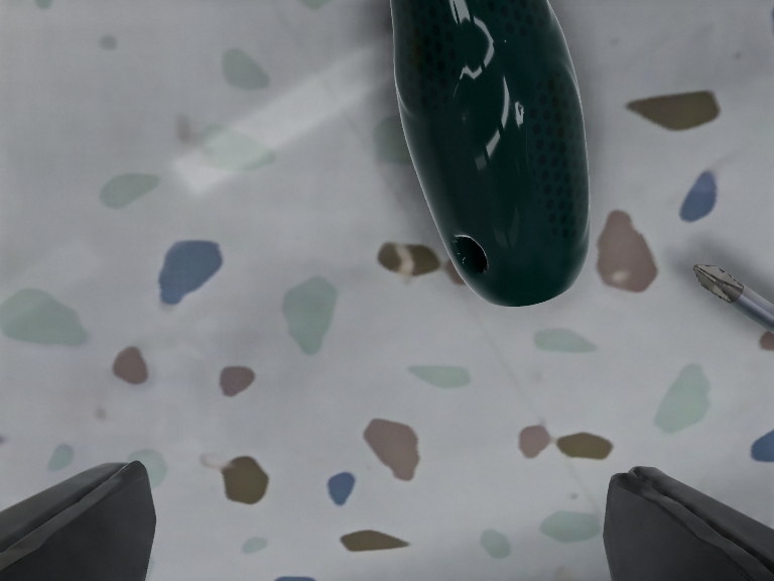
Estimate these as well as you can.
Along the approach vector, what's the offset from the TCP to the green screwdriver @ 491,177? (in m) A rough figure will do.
0.05 m.
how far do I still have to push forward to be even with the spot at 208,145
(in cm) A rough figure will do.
8 cm.
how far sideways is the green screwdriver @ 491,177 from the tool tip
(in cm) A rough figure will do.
2 cm right.
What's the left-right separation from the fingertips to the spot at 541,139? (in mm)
26 mm right.
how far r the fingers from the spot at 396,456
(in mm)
110 mm.
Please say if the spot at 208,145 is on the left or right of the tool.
Left.
